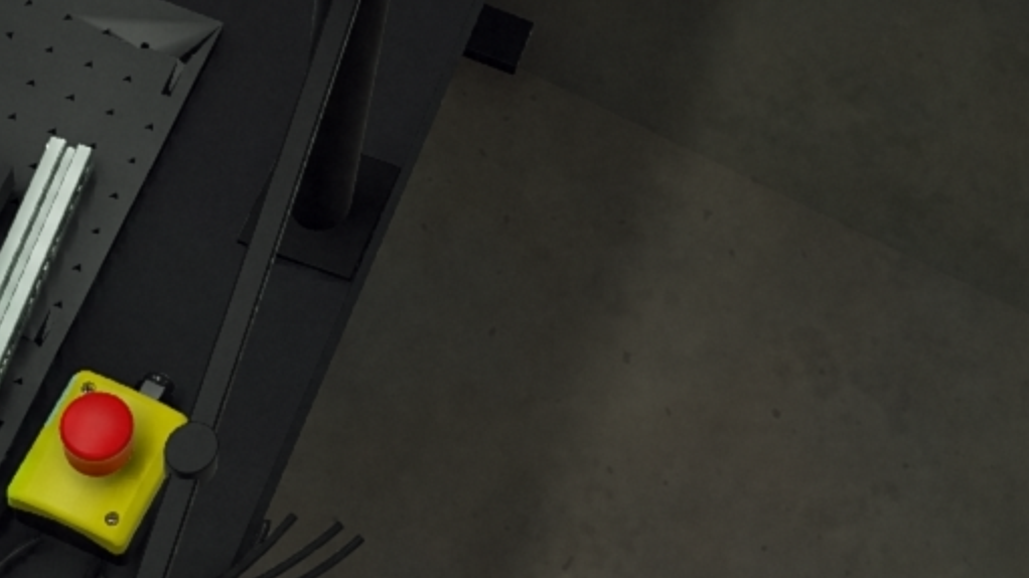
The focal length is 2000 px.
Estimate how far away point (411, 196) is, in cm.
218.0
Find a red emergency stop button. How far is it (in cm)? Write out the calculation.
Location: (105, 436)
Edges: (89, 392), (106, 474)
Apparent size = sqrt((106 - 89)^2 + (474 - 392)^2) = 84 px
Physical size: about 4.7 cm
Distance from the camera = focal length * physical size / apparent size = 2000 * 4.7 / 84 = 111.9 cm
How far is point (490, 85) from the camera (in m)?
2.27
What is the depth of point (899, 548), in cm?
213.3
